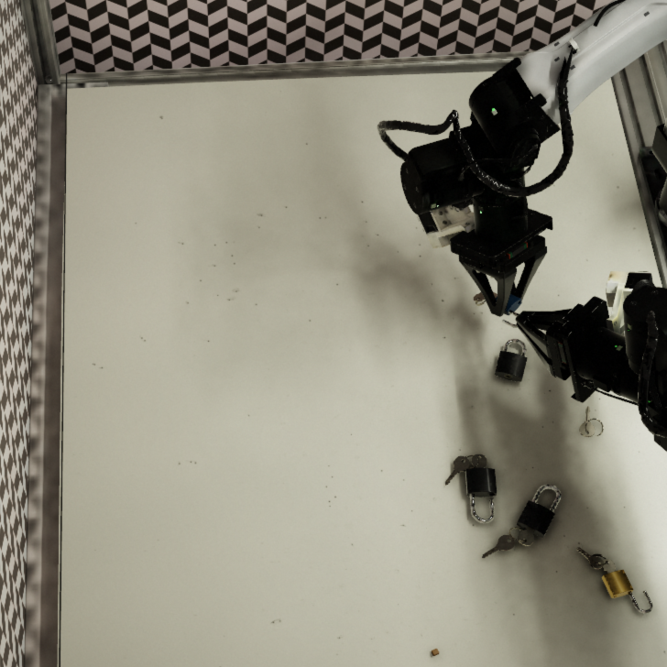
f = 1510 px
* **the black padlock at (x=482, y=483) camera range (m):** 1.60
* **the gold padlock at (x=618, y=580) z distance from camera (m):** 1.55
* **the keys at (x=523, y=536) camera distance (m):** 1.58
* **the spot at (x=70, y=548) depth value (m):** 1.56
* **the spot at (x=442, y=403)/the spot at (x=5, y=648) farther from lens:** spot at (x=442, y=403)
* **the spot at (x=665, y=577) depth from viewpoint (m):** 1.57
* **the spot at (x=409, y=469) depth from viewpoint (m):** 1.63
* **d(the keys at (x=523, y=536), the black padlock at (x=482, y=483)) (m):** 0.07
